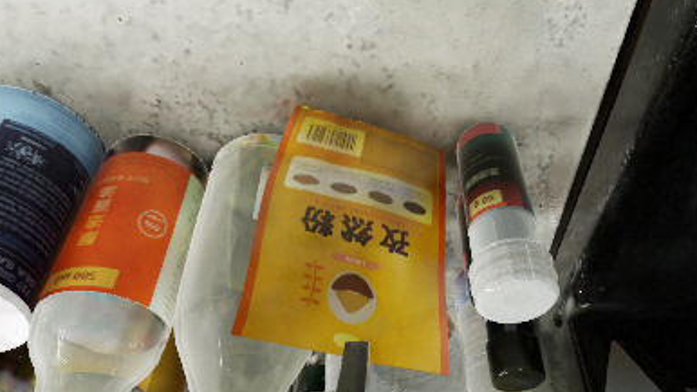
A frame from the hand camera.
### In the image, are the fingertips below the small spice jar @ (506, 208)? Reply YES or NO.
YES.

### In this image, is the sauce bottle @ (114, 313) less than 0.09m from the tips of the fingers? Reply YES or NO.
NO.

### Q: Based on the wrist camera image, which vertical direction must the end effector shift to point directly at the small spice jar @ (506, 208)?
Up.

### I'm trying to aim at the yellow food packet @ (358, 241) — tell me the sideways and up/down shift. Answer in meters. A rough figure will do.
0.05m left and 0.01m up.

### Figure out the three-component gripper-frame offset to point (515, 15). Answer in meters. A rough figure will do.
0.04m right, 0.13m up and 0.18m forward.

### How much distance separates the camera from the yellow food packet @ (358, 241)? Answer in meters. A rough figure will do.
Roughly 0.31m.

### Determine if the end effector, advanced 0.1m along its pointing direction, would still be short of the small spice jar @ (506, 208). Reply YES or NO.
YES.

